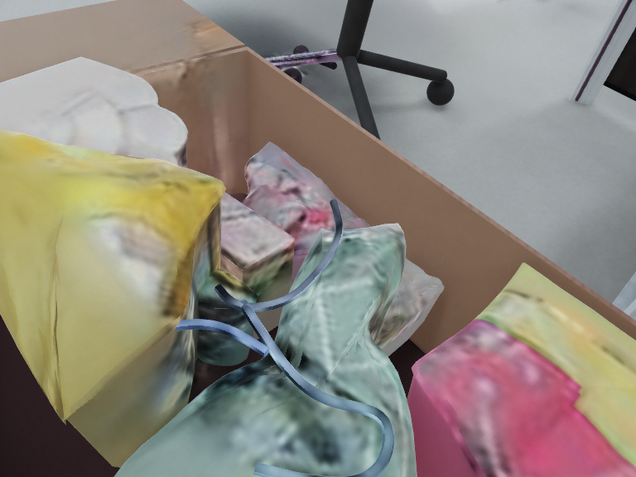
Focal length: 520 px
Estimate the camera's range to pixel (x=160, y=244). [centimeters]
around 27 cm
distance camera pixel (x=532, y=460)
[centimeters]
around 23 cm
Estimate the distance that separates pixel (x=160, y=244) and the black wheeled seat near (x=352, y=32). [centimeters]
around 78 cm
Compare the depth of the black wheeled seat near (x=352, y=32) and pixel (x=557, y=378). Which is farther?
the black wheeled seat near (x=352, y=32)
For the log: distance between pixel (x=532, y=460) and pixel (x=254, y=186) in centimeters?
around 29 cm
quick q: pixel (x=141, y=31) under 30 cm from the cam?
nope
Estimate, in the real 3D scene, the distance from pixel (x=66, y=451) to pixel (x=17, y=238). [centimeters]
around 18 cm
